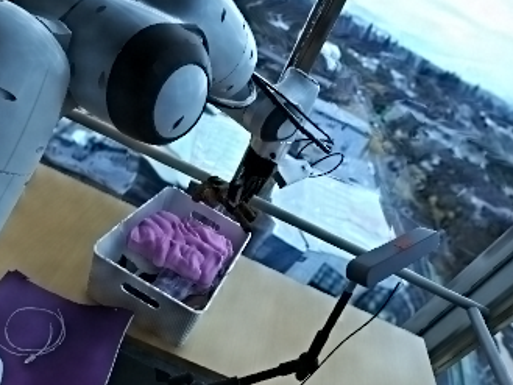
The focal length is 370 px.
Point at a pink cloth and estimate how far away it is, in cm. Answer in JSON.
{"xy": [173, 234], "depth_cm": 99.5}
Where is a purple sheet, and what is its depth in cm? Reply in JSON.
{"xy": [74, 359], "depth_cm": 72.6}
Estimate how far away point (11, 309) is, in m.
0.752
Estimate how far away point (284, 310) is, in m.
1.155
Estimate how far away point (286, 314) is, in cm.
114.8
